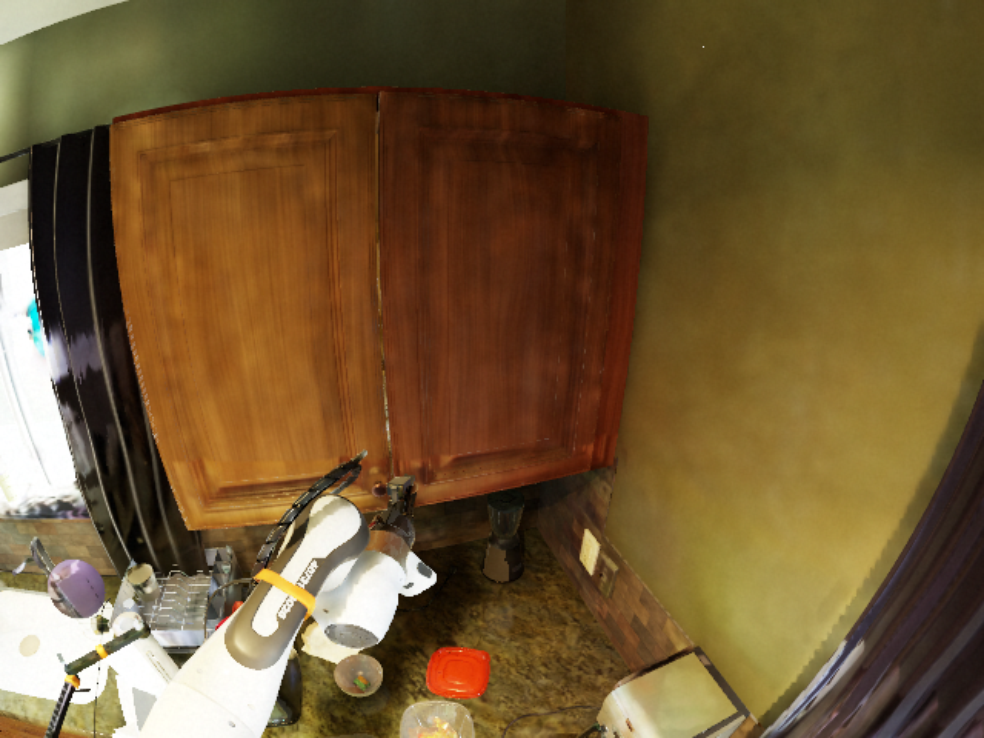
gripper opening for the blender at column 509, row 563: 0.119 meters
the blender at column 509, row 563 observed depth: 1.292 meters
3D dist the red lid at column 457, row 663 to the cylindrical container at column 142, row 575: 0.998 meters
